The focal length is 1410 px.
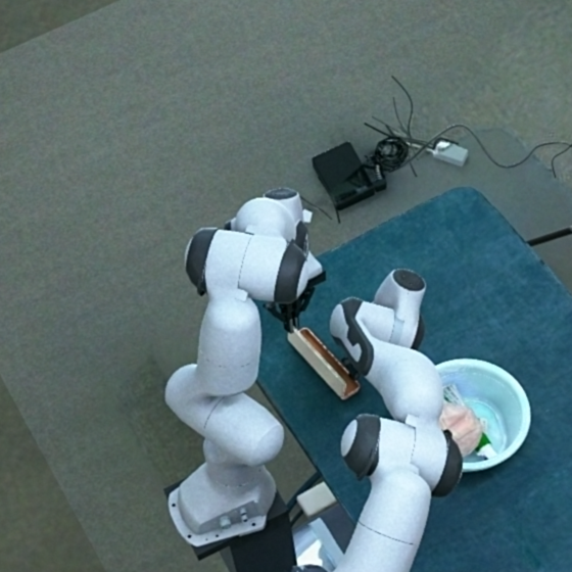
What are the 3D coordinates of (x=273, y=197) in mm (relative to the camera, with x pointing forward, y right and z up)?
(2881, -26, 181)

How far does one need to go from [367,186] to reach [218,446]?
5.977 ft

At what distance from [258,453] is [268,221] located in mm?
426

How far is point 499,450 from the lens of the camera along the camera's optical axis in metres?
2.950

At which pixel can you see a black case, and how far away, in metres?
[356,184], 4.306 metres

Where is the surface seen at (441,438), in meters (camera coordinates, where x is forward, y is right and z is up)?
(2.449, 0.272, -0.267)

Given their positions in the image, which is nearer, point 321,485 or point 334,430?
point 334,430

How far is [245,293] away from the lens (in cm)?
244.6

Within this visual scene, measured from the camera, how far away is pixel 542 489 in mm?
2896

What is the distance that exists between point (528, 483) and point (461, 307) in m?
0.457

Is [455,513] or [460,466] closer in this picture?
[460,466]

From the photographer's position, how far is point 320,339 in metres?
3.145

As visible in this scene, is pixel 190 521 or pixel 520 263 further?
pixel 520 263

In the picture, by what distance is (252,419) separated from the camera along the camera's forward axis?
2.578 m

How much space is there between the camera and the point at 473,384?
118.43 inches

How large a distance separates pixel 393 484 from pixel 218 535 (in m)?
0.638

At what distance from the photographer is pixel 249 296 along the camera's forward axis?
2.467 metres

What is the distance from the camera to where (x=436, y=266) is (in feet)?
10.611
